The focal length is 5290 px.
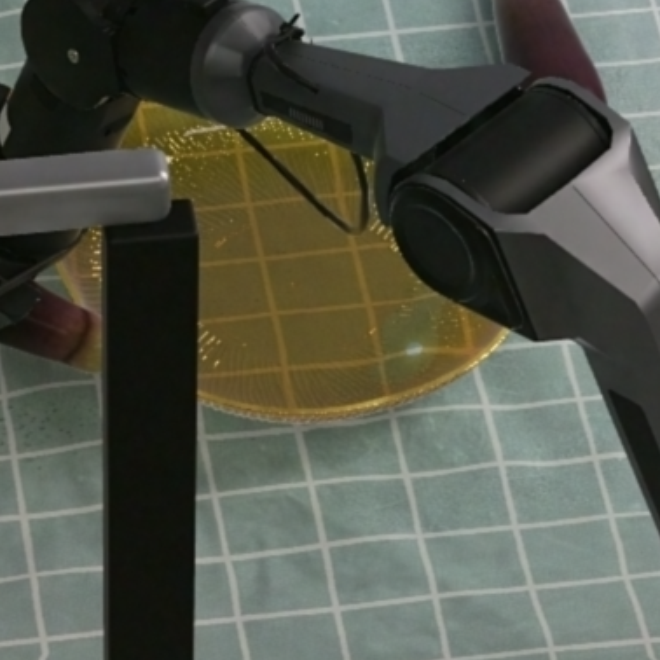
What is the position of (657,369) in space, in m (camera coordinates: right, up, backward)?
(0.138, -0.017, -2.229)

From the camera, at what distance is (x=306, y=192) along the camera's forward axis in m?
2.577

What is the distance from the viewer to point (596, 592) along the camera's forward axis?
8.404ft

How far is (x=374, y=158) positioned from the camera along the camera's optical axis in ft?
7.456

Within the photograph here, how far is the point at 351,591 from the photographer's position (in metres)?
2.559

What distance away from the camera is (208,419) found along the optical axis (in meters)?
2.632

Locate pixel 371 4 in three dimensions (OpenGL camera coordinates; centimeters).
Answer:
(2.2, 17.5, -284.6)

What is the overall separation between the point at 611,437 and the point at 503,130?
413 millimetres

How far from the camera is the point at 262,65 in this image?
2.329 m

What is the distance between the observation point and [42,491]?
2.598m

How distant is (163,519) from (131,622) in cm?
6.3

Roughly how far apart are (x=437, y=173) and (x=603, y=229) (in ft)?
0.242

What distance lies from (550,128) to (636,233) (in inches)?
2.37

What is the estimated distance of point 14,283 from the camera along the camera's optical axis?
250.6 cm

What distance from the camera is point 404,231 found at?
2.252 metres

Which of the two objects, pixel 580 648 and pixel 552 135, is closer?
pixel 552 135

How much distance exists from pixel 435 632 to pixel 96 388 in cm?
22.6

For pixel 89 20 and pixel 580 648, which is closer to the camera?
pixel 89 20

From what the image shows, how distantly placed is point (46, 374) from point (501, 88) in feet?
1.481

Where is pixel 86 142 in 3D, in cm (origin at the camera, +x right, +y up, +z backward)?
(-11.3, 8.7, -244.7)
